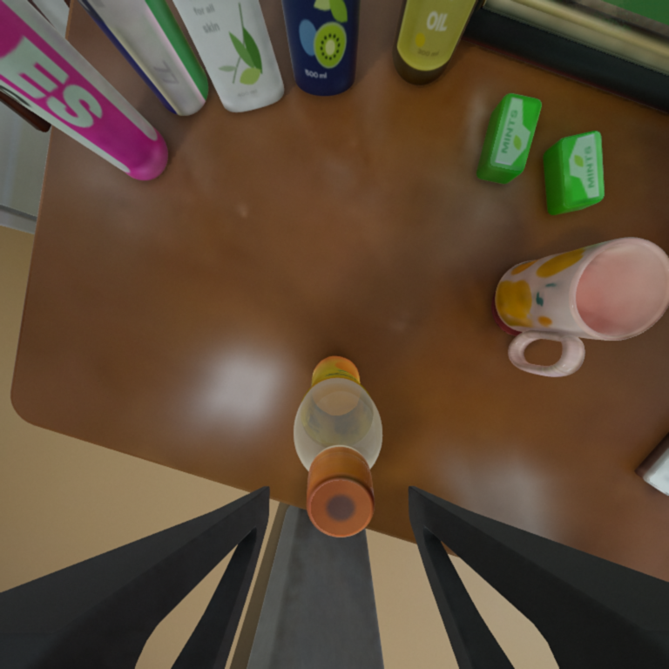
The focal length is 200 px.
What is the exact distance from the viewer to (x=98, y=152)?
222 mm

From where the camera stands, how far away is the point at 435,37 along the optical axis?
20.7 centimetres

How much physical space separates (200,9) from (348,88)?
0.523 ft

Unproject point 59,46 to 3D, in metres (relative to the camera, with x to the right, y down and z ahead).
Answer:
(-0.224, -0.235, 0.162)

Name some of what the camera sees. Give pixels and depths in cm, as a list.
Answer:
- pink mug [617, 273]: 21.4 cm
- tall cylindrical tube [37, 83]: 16.0 cm
- white body wash bottle [233, 43]: 19.3 cm
- drink bottle [318, 424]: 12.1 cm

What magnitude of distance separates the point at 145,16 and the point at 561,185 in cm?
47.1

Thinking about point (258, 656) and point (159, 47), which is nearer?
point (159, 47)

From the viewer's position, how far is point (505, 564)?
41 mm

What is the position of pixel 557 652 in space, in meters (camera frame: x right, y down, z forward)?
(0.036, 0.051, 0.032)

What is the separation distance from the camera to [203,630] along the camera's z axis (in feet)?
0.179

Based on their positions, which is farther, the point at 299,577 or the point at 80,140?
the point at 299,577

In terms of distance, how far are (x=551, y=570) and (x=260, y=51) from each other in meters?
0.389

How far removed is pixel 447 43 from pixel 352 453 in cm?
40.6

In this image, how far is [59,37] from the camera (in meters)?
0.164

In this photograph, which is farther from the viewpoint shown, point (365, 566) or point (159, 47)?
point (365, 566)

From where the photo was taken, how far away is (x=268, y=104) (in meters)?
0.256

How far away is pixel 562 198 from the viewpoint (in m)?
0.250

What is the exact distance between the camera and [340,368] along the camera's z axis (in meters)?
0.224
